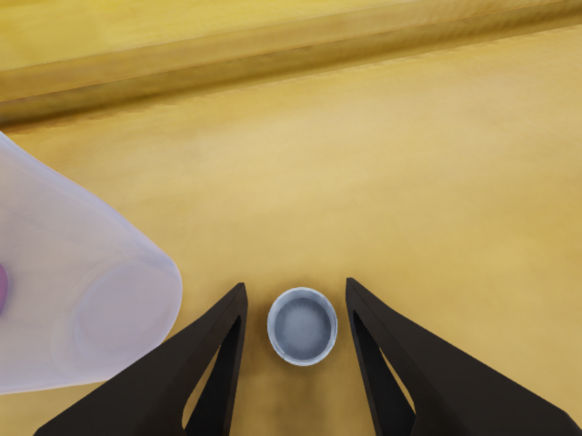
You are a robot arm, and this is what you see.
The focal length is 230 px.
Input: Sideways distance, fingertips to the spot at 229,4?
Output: The arm's lateral step to align the jaws with the spot at 229,4 is 6.6 centimetres to the left.
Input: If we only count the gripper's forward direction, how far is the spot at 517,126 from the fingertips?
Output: Along the gripper's pointing direction, the spot at 517,126 lies ahead of the fingertips by 11.8 centimetres.
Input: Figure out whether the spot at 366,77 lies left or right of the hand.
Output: Relative to the end effector, the spot at 366,77 falls on the right.
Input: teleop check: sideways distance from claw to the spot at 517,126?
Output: The side-to-side move that centers the gripper on the spot at 517,126 is 18.7 centimetres to the right.
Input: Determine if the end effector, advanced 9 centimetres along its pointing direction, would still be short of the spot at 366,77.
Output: yes
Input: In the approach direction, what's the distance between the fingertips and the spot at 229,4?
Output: For the fingertips to be even with the spot at 229,4, the arm must advance 22.3 centimetres.
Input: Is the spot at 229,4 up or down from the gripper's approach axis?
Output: In gripper coordinates, the vertical direction toward the spot at 229,4 is up.
